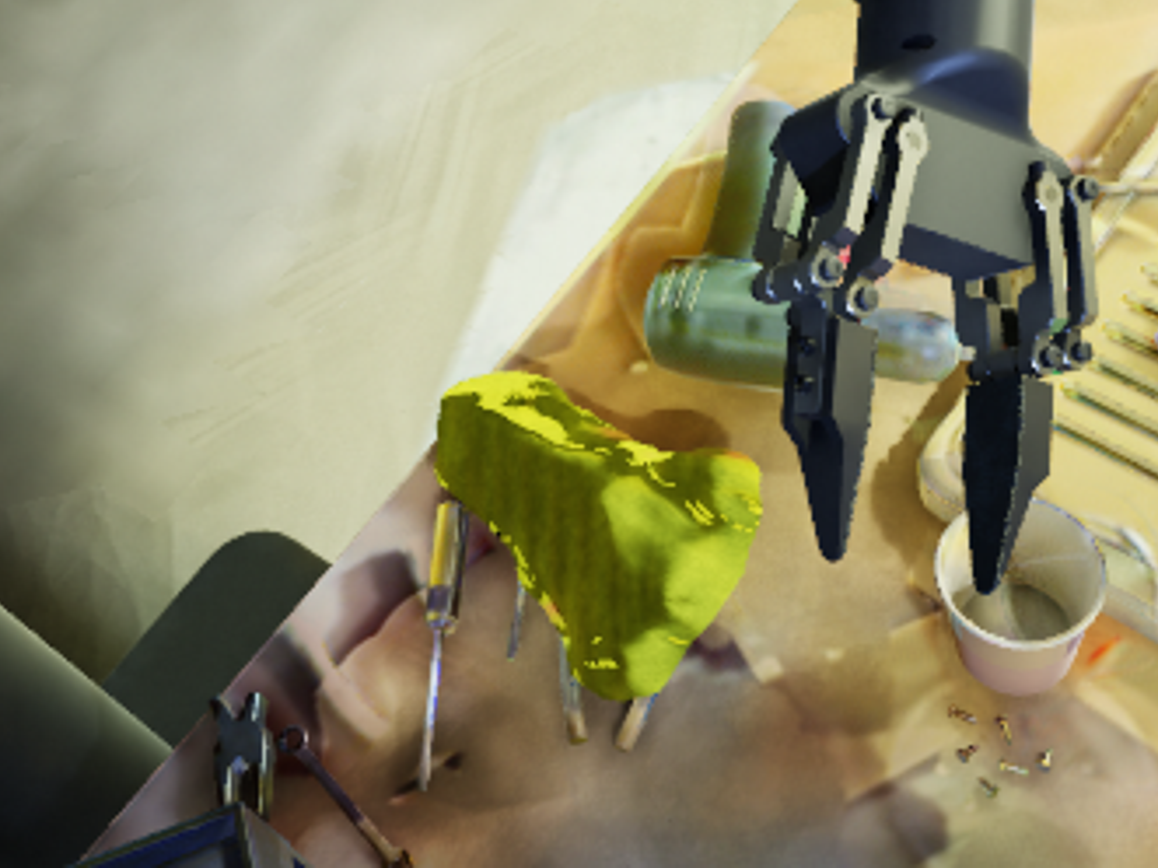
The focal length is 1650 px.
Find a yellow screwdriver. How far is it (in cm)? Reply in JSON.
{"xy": [446, 603], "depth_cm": 86.6}
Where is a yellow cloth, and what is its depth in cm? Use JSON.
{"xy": [599, 526], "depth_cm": 83.0}
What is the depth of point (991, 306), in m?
0.47
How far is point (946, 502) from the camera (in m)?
0.83
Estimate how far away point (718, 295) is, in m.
0.87
